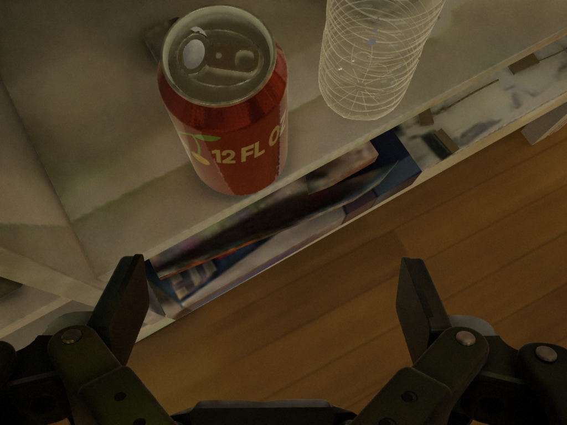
**Depth to the red soda can at 247,151, please. Measure in cm. No need to be exact. Number only.**
27

**What's the distance to the surface at 386,213 from the camera position? Measure in cm. No need to be exact. Number only.**
73

**Now find how far the red soda can at 247,151 is from the surface at 448,51. Measure in cm. No need to be exact. Number only.**
20

**How far off is the surface at 135,142 from whoever took this picture? Measure in cm. No need to be exact. Number only.**
36

**How far is the surface at 355,246 to the surface at 6,249? Measure in cm. No need to be exact. Number only.**
53

**How long would a straight line from the surface at 135,142 to the surface at 129,85 be? Measure in cm. No need to be exact. Number only.**
5

